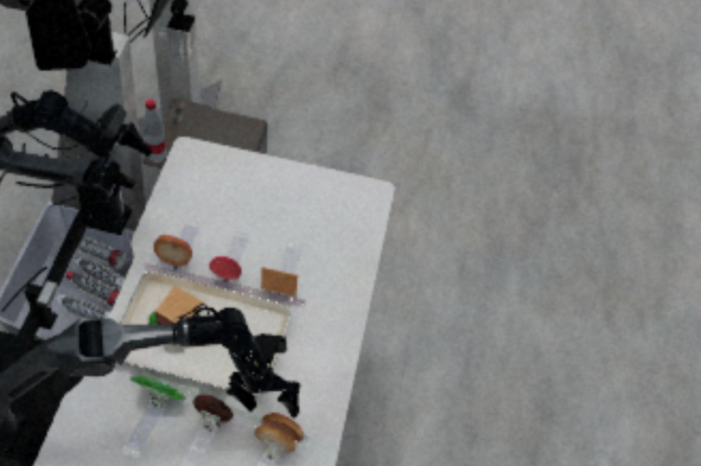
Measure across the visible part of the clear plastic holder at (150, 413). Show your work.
True size ~ 14.4 cm
Edges: (130, 456), (160, 393)
Size in pixels = sqrt((160 - 130)**2 + (456 - 393)**2) = 70 px
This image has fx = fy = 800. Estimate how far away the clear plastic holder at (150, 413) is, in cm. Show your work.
Depth = focal length * true size / size in pixels = 800 * 14.4 / 70 = 164.6 cm
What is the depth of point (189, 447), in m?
1.698
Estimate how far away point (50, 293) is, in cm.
173.0
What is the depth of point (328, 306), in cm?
192.4
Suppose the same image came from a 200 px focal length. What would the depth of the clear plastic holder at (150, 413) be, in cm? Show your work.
Depth = focal length * true size / size in pixels = 200 * 14.4 / 70 = 41.1 cm
